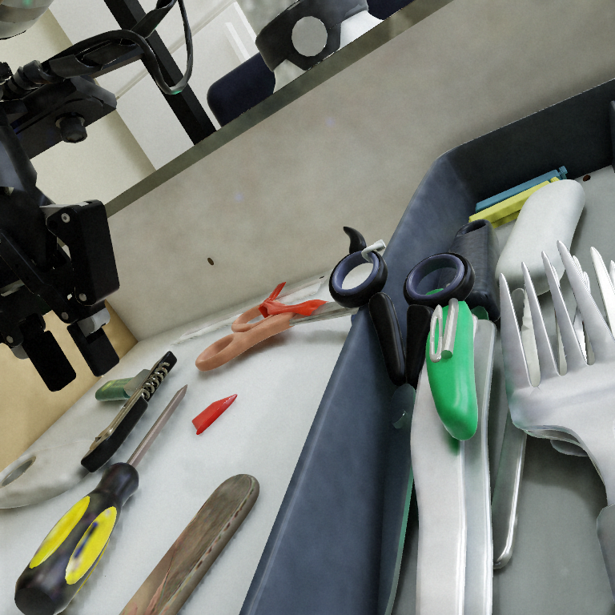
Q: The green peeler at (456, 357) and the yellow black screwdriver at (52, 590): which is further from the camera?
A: The yellow black screwdriver.
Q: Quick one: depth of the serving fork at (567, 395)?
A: 153mm.
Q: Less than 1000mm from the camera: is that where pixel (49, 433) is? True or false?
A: True.
